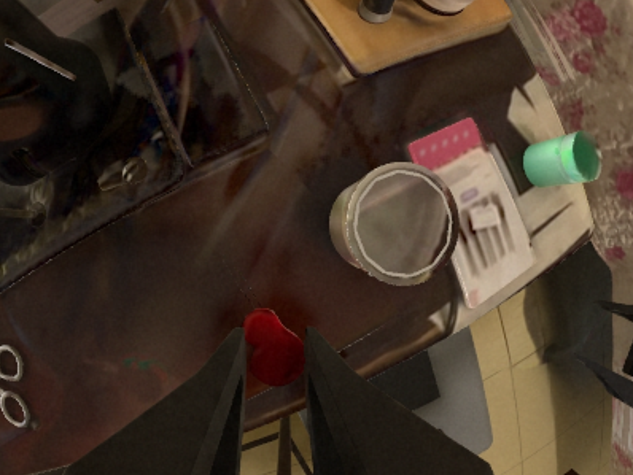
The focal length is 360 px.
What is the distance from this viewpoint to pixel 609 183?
53.7 cm

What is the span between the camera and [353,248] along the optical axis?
0.147 metres

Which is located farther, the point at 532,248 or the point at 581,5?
the point at 581,5

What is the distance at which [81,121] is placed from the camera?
15.5 cm

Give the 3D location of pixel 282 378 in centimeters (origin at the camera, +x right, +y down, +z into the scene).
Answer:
(-1.1, 4.6, 11.0)

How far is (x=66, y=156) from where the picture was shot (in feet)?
0.540

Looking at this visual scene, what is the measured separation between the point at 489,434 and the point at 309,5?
1.062m

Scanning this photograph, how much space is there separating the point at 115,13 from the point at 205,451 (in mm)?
248

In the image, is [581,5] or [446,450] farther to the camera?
[581,5]

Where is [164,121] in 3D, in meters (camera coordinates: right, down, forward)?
(-0.082, -0.065, 0.178)

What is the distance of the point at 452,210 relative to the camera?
153mm

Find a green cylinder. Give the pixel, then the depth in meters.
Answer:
[544, 154], 0.188 meters

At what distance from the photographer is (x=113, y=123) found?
0.572ft

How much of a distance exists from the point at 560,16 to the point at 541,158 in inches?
22.43

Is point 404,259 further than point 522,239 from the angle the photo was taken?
No

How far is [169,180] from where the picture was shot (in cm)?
17.6

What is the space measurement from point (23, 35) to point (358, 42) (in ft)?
0.563

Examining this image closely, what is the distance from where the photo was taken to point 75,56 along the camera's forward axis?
0.483 ft
